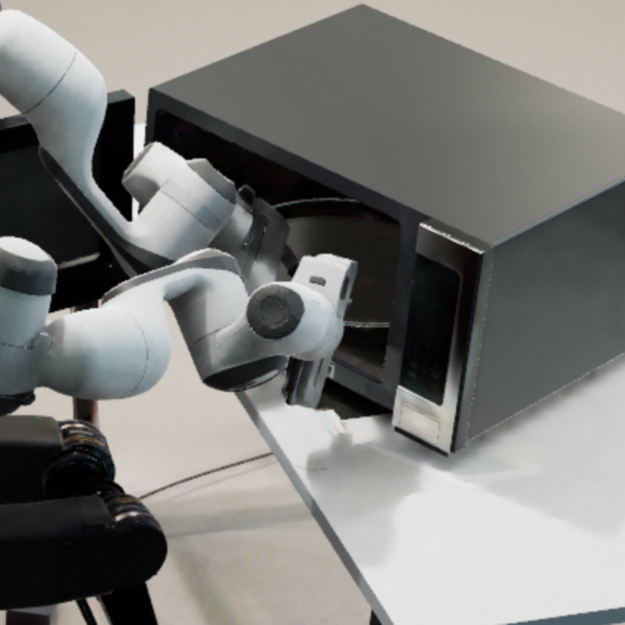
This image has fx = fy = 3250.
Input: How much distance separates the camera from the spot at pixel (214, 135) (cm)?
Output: 455cm.
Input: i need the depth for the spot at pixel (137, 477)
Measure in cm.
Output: 557cm.
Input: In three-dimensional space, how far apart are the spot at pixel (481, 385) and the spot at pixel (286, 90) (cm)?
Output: 52cm.
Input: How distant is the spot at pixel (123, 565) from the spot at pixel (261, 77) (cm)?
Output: 70cm.
